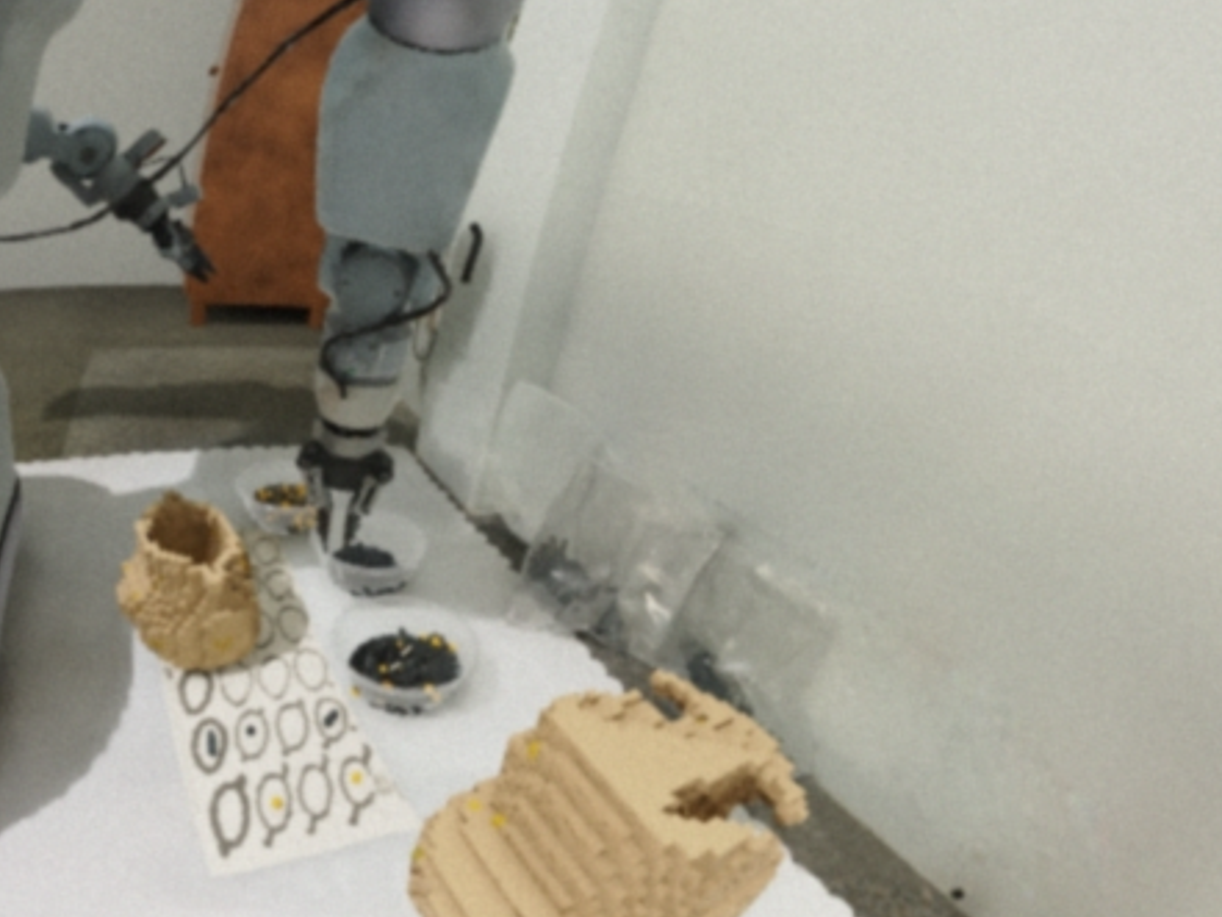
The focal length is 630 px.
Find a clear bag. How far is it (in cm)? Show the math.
Location: (655, 621)
Edge pixels: (626, 650), (692, 512)
Span in pixels = √((692 − 626)² + (650 − 512)²) = 153 px
True span ≈ 18.4 cm
Depth = focal length × true span / span in pixels = 630 × 18.4 / 153 = 75.8 cm
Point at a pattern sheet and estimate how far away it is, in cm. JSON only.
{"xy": [328, 818], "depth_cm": 43.8}
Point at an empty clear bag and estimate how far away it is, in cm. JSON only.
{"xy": [527, 433], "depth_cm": 87.4}
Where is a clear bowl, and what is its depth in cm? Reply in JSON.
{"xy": [378, 610], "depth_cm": 62.7}
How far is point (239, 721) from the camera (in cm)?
49.0
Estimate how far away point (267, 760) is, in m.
0.466
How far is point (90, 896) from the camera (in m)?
0.294
